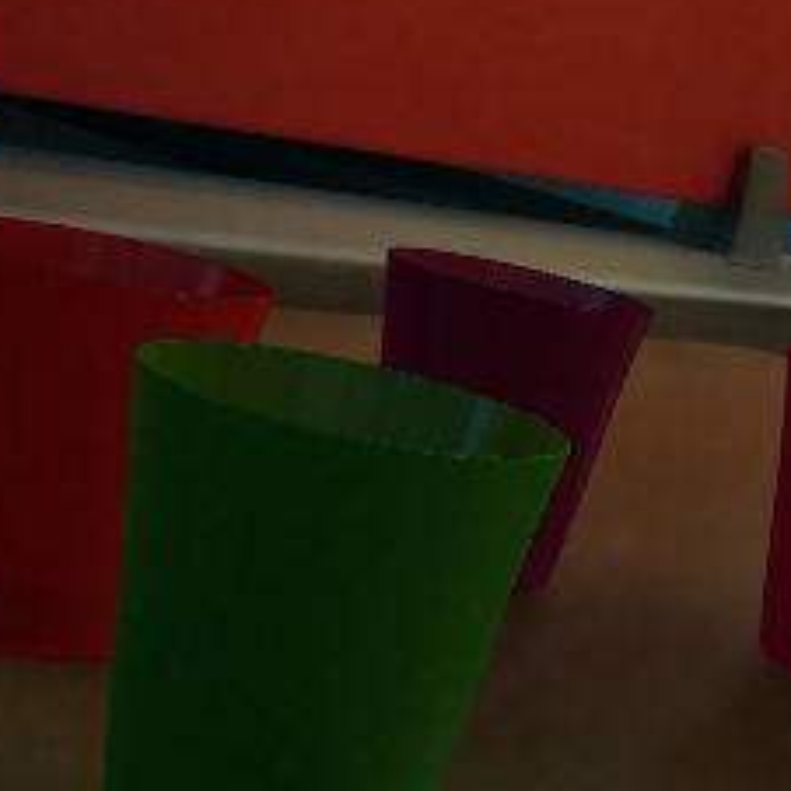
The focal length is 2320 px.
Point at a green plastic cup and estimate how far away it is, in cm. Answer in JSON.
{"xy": [288, 659], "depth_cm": 37.1}
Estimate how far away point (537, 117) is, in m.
1.274
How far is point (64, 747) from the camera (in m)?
0.440
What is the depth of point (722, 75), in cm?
139.1
